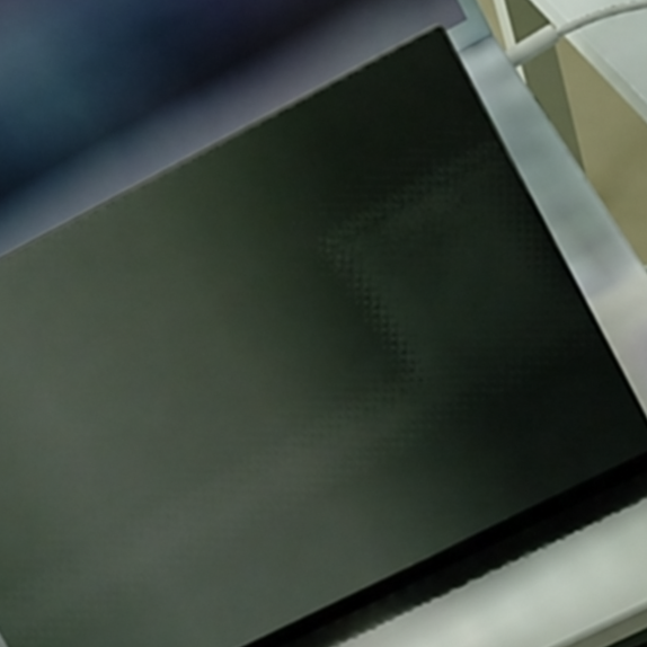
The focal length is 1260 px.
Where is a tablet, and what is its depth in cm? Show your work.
Pixel: (224, 326)
Endpoints: (135, 183), (357, 609)
Apparent size = sqrt((357 - 135)^2 + (609 - 183)^2) = 480 px
Real size: about 13.6 cm
Distance from the camera = focal length * real size / apparent size = 1260 * 13.6 / 480 = 35.7 cm
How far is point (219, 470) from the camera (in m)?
0.354
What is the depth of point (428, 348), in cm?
34.6
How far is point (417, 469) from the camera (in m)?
0.351
